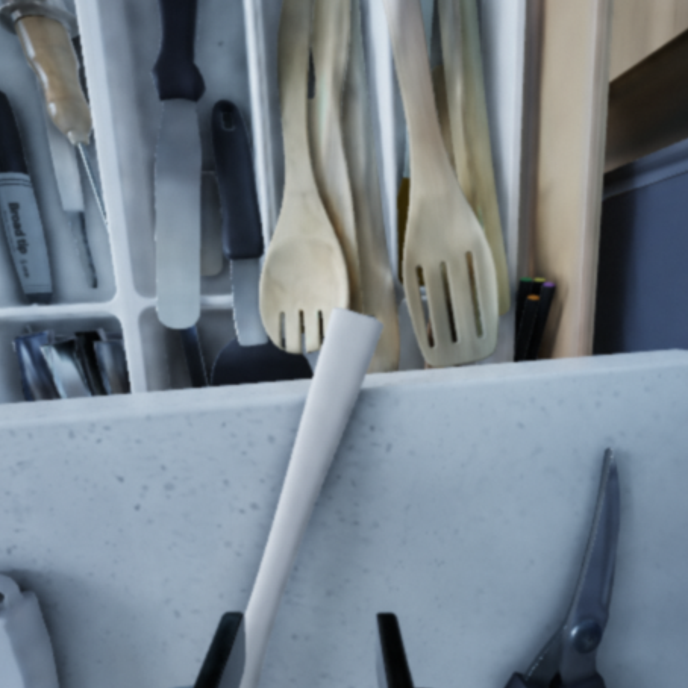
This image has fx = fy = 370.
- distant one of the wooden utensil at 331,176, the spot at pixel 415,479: the wooden utensil at 331,176
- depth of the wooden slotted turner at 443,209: 10.0 inches
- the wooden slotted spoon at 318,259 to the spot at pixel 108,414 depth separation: 4.1 inches
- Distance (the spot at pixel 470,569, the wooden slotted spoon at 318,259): 8.1 inches
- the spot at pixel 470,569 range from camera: 7.5 inches
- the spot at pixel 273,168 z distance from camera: 11.6 inches
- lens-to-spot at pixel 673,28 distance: 47.0 inches
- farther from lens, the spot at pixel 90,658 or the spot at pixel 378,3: the spot at pixel 378,3
